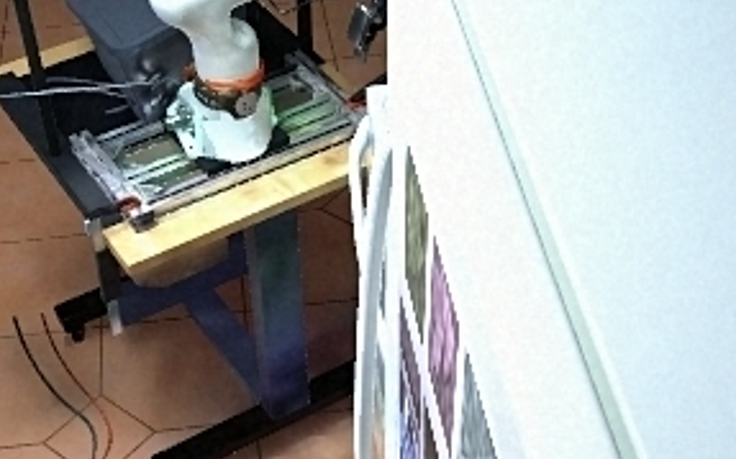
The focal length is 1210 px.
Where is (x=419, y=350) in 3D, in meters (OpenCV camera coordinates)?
(0.038, 0.088, 0.886)

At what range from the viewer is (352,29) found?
1.744 meters

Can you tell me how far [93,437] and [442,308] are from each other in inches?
81.92

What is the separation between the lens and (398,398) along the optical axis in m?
1.049

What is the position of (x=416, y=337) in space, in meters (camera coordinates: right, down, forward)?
(0.036, 0.080, 0.893)

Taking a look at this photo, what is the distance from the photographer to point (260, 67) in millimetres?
2102

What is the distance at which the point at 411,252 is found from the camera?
876mm

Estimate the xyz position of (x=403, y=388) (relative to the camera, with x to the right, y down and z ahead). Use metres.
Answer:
(0.030, 0.132, 1.004)

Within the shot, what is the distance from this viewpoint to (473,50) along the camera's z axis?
0.811 metres

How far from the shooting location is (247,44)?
6.697 feet

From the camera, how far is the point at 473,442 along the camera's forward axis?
2.276 feet

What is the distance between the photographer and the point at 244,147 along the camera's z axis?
2156mm

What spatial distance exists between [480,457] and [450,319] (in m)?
0.095

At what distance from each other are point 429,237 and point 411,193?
7.0cm

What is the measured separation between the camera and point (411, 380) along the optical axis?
948 millimetres

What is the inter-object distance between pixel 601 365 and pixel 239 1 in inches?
58.59

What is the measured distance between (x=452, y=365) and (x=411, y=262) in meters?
0.154
